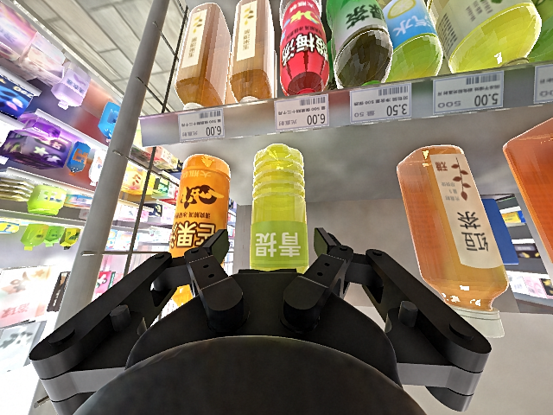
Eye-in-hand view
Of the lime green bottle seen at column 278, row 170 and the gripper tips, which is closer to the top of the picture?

the lime green bottle seen at column 278, row 170

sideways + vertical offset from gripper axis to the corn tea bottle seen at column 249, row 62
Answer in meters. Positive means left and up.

(+0.029, +0.190)

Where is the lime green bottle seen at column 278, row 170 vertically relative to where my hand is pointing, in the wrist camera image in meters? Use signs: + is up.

+0.060

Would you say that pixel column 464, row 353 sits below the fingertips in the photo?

yes

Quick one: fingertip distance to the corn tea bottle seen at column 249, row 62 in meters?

0.214

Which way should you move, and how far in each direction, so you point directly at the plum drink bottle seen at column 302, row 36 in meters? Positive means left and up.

(-0.036, +0.213)

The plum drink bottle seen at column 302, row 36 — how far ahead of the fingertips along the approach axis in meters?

0.090

